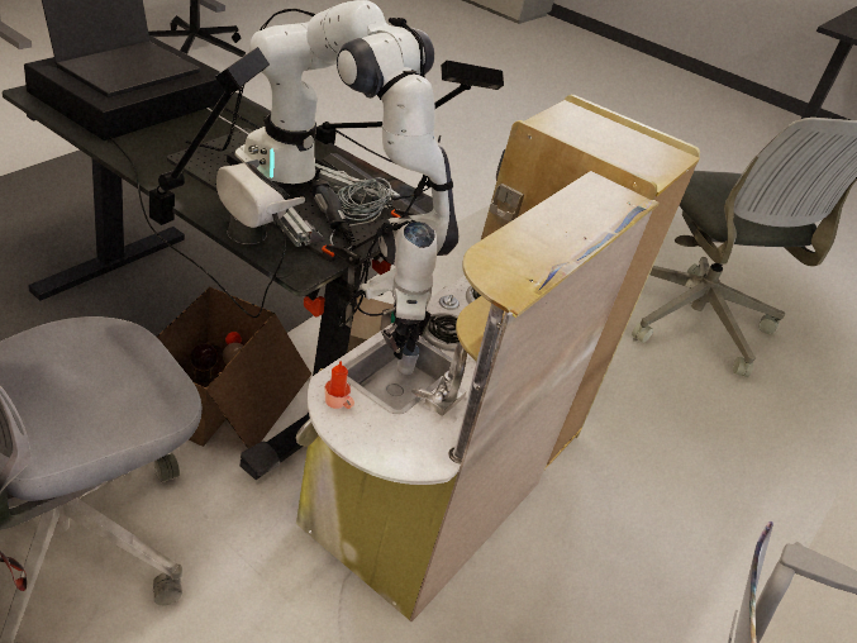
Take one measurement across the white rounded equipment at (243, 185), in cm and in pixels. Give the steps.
Real size ≈ 18.5 cm
Endpoints: (220, 167), (282, 217)
Size in the image = √((282 - 220)² + (217 - 167)²) = 80 px
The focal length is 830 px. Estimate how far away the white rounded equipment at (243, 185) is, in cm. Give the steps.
Depth = focal length · real size / size in the image = 830 · 18.5 / 80 = 191.9 cm
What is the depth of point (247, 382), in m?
2.373
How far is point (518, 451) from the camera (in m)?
2.016
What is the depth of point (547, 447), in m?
2.277
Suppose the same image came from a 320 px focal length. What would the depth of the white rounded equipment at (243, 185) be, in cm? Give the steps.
Depth = focal length · real size / size in the image = 320 · 18.5 / 80 = 74.0 cm
